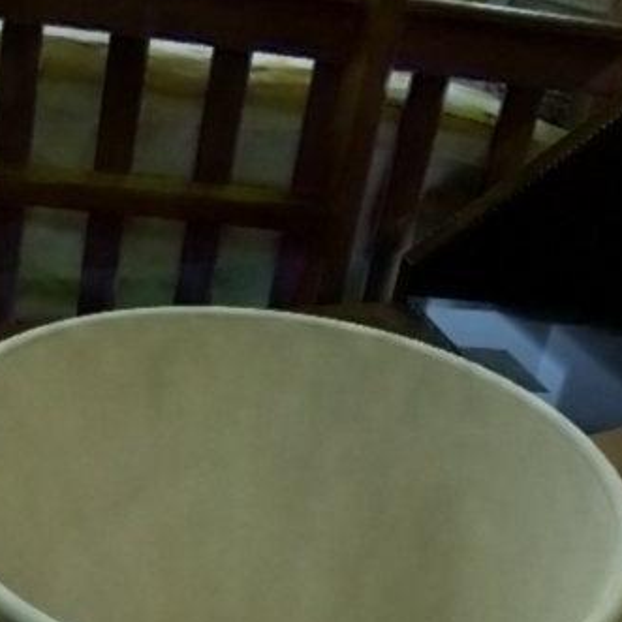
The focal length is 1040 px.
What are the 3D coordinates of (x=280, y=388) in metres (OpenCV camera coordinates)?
(-0.005, 0.013, 0.173)

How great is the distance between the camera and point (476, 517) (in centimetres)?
16.2

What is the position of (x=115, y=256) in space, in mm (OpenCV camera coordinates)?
(-200, -56, 1045)

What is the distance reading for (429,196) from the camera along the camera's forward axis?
1.15m

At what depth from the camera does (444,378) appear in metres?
0.16

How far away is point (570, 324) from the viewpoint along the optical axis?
1.846 ft

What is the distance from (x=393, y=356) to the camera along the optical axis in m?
0.17

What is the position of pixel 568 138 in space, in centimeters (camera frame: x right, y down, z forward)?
(13.0, -8.9, 56.0)

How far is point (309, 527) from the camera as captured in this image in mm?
179

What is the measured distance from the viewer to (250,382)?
0.565 feet

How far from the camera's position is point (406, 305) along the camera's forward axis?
0.54 metres

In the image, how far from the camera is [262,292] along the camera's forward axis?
114.5 cm
